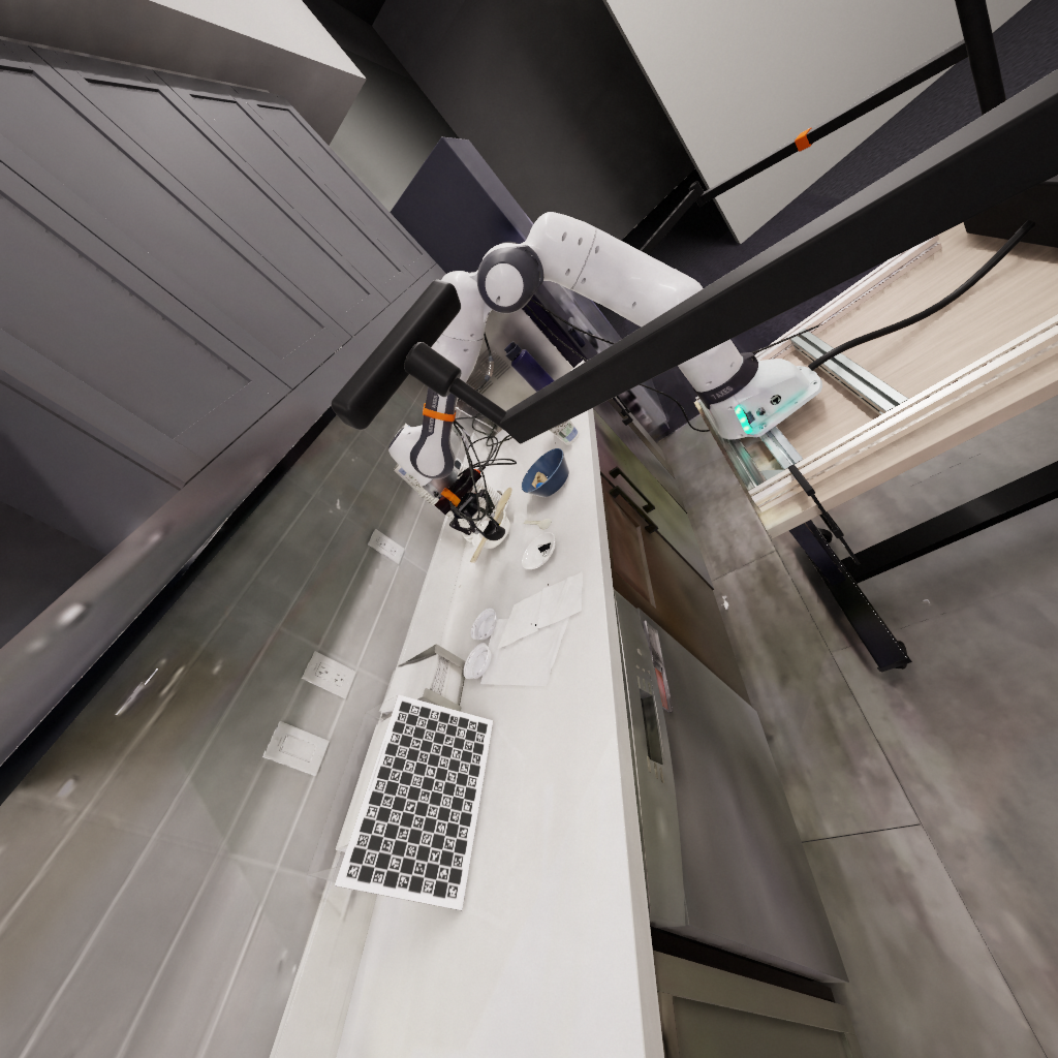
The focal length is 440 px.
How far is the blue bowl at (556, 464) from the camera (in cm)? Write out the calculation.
True size ≈ 15.7 cm
Opposite edges: (528, 493), (565, 457)
Apparent size = √((565 − 528)² + (493 − 457)²) = 52 px
Depth = focal length × true size ÷ apparent size = 440 × 15.7 ÷ 52 = 132.8 cm
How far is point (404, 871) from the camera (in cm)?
72.0
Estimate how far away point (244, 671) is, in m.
0.92
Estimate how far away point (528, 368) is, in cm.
186.2
